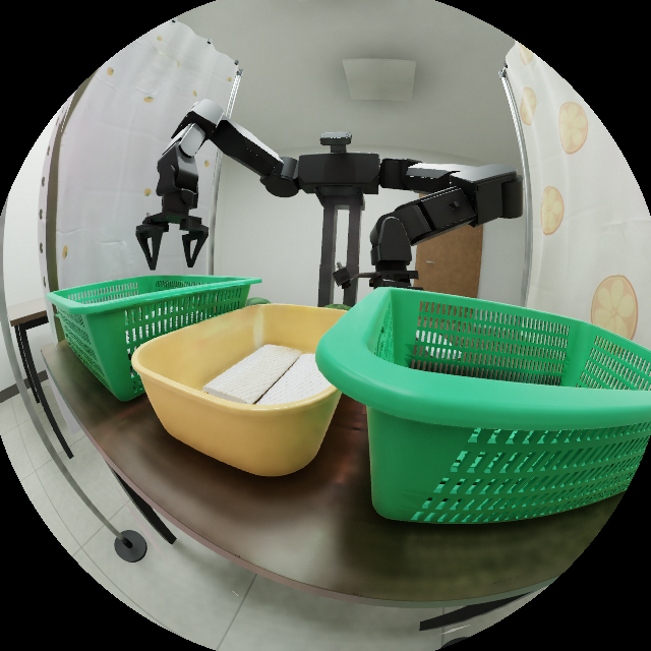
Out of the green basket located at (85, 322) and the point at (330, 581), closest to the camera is the point at (330, 581).
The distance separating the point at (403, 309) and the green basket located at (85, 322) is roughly 0.334 metres.
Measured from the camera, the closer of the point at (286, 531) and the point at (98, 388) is the point at (286, 531).
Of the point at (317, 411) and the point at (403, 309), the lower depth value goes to the point at (317, 411).
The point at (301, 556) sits 0.076 metres from the camera.
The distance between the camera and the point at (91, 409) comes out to 0.140 metres.
